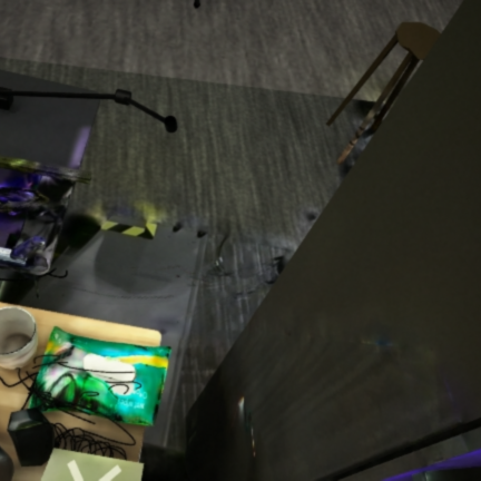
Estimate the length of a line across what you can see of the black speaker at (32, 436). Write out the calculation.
Actual size ~ 7.0 cm
Endpoints: (13, 444), (53, 428)
Size in the image = sqrt((53 - 13)**2 + (444 - 428)**2) = 43 px
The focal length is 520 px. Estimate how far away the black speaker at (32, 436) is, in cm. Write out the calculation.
Depth = focal length * actual size / size in the image = 520 * 7.0 / 43 = 84.7 cm
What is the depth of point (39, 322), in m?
1.073
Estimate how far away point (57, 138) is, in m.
1.512
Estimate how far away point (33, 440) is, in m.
0.850
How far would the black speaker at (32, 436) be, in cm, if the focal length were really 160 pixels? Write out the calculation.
Depth = focal length * actual size / size in the image = 160 * 7.0 / 43 = 26.0 cm
